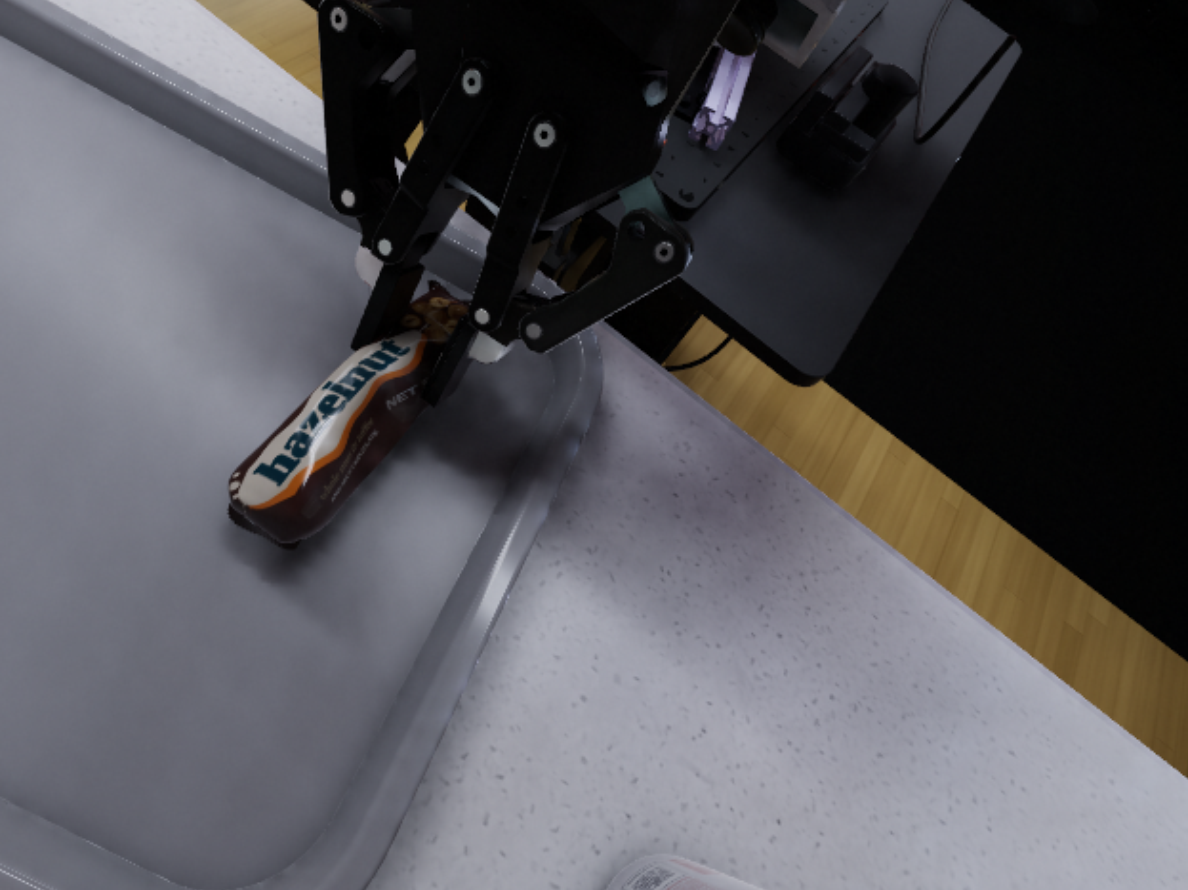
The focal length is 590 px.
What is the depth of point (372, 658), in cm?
22.4
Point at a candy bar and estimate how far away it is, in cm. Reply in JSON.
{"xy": [319, 441], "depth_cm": 20.1}
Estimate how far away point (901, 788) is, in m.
0.26
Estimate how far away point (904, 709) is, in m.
0.27
